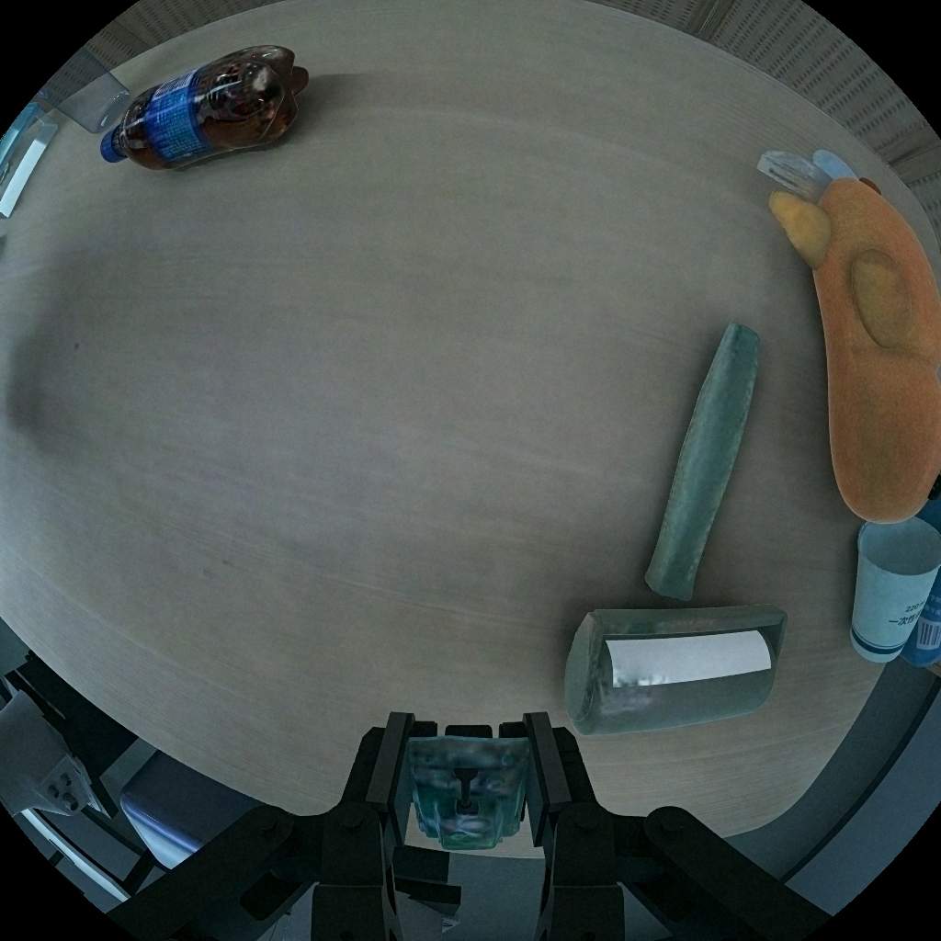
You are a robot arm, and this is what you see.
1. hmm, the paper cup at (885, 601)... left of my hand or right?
From the hand's current position, the paper cup at (885, 601) is to the right.
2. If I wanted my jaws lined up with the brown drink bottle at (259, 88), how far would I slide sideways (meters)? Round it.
Lining my fingers up with the brown drink bottle at (259, 88) takes a sideways move of 0.11 m to the left.
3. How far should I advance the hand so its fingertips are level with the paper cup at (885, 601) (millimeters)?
The axial distance from the jaws to the paper cup at (885, 601) is 42 mm.
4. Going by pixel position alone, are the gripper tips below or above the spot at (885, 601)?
The gripper tips appear below the spot at (885, 601) in the 2D image.
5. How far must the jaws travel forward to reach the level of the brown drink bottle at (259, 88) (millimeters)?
For the fingertips to be even with the brown drink bottle at (259, 88), the arm must advance 49 mm.
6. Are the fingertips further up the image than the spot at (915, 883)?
Yes.
